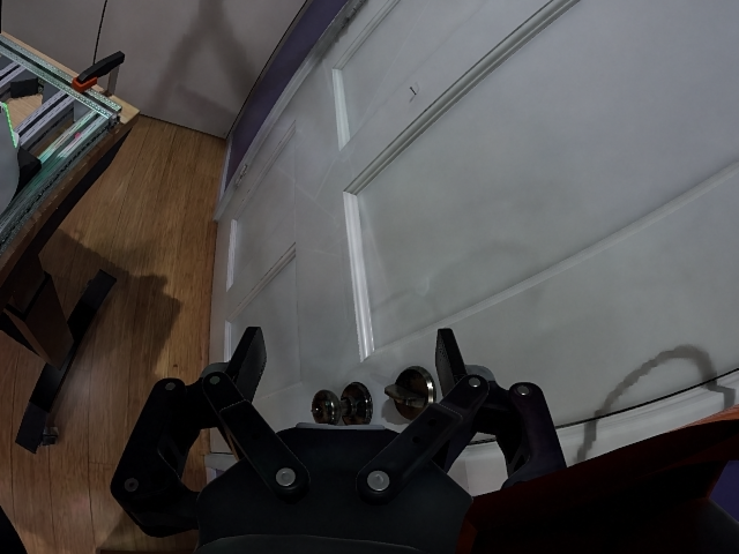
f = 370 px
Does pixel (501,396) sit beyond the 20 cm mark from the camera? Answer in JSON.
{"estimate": false}

